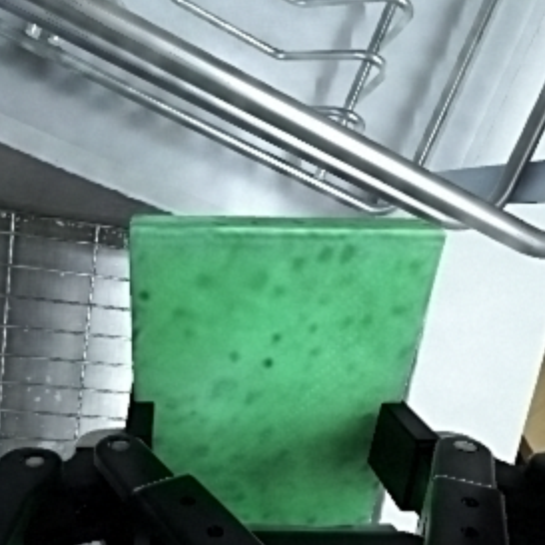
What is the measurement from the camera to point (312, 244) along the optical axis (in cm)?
13.4

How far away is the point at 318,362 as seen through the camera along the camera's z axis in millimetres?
144

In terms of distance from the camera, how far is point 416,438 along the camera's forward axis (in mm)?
133

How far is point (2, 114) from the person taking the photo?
0.822ft

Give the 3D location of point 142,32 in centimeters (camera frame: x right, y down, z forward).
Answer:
(-3.6, -6.0, 14.9)

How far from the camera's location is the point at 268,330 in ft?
0.455

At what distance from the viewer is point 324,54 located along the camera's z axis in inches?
10.06

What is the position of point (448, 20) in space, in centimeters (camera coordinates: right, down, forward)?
(8.4, -12.3, 32.9)

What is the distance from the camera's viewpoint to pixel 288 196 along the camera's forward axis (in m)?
0.302

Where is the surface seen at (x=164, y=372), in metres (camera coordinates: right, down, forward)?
(-0.029, 0.027, 0.136)

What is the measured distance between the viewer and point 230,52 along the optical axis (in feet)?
0.947

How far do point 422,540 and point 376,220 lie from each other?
79mm

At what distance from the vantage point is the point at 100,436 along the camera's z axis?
4.77 inches
